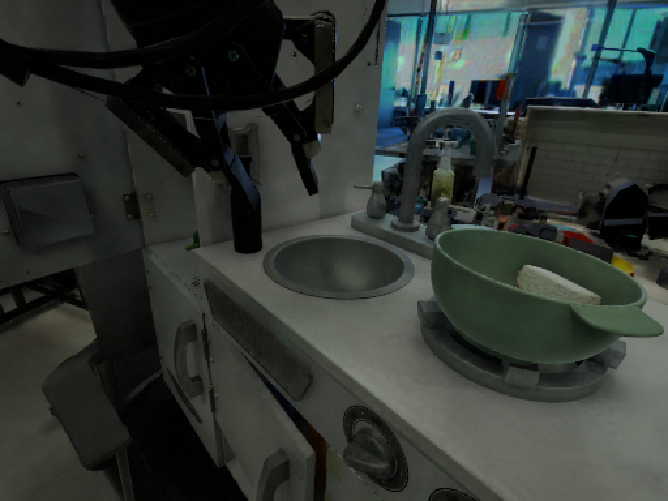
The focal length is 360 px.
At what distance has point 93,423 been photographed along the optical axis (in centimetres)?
46.9

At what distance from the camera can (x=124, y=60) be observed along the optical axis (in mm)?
118

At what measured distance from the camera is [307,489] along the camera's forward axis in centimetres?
29.9

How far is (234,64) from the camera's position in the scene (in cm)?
19.4

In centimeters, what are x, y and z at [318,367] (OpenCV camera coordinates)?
(-1.1, 8.9, 27.4)

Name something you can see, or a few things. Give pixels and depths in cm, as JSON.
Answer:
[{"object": "light green bowl", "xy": [544, 334], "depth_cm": 18.3}, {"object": "spray bottle", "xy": [439, 188], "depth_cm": 144.2}]

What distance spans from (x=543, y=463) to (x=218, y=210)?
373 millimetres

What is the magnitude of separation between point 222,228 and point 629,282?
381 mm

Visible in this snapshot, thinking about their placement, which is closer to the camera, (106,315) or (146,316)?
(106,315)

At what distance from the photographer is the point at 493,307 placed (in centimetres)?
19.1

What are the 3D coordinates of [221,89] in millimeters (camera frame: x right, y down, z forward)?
(-65, -93, 208)

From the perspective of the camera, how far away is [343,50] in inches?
18.35

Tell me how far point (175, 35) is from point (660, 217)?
126.9 cm

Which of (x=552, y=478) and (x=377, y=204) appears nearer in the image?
(x=552, y=478)

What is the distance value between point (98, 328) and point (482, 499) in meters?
0.64

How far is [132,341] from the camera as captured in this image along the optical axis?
0.69 meters

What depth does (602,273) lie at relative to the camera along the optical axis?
0.24m

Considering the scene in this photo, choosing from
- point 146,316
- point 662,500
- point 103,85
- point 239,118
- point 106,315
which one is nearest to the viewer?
point 103,85
